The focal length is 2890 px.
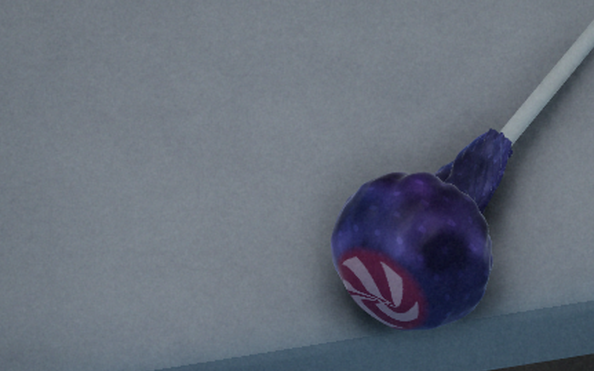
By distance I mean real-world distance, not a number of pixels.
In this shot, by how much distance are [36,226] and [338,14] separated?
0.228ft

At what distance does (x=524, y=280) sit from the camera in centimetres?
50.2

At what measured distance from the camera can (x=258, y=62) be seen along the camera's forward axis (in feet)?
1.72

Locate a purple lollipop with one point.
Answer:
[437, 272]

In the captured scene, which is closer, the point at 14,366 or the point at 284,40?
the point at 14,366

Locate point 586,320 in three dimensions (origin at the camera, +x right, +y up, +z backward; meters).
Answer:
(0.051, -0.024, -0.507)

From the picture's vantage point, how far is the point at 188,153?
0.51m

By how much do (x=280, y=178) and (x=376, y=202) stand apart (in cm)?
3.4

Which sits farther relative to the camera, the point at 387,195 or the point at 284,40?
the point at 284,40

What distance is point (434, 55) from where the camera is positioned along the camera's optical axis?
0.53m

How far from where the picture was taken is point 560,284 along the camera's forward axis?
1.646 feet

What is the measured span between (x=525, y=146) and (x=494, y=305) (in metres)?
0.03

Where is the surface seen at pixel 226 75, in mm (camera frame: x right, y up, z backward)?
(-13, 20, -523)

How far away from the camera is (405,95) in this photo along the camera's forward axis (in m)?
0.52

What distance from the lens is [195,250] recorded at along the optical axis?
19.86 inches

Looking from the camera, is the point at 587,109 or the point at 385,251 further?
the point at 587,109

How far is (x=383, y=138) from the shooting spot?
516mm

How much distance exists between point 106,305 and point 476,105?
0.08 meters
